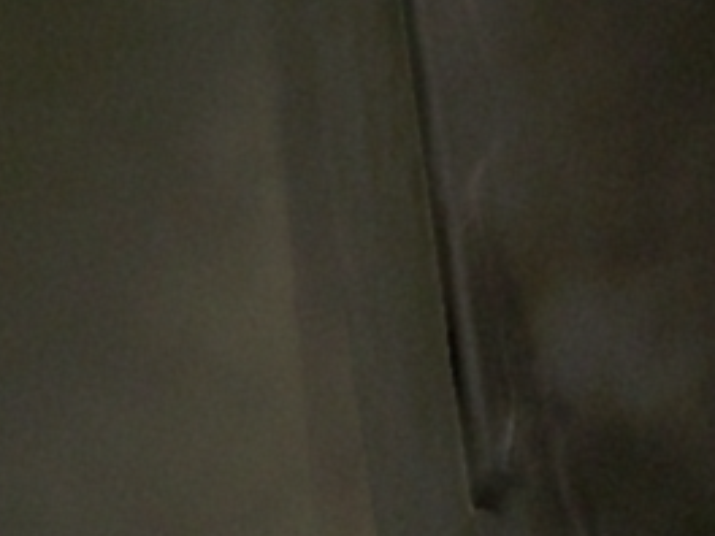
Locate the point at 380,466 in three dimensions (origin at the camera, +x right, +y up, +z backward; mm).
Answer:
(23, -206, -1118)

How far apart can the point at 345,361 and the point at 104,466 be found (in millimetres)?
394

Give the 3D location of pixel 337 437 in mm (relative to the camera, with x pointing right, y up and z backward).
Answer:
(-31, -250, -1597)

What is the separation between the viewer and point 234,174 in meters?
1.783

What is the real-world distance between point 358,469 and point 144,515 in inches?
12.42

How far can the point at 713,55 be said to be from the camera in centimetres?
49.4

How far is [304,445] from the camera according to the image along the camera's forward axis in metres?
1.582

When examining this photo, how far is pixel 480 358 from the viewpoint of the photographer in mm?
694

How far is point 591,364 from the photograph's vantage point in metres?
0.583

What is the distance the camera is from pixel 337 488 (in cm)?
155.9

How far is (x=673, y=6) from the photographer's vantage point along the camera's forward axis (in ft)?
1.720

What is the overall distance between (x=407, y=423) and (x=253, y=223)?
0.822 m

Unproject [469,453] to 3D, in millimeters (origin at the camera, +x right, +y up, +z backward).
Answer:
(73, -122, -714)

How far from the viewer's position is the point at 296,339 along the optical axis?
1661 mm

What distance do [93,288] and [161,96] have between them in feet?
1.239

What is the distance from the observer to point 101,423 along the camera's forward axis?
1546mm
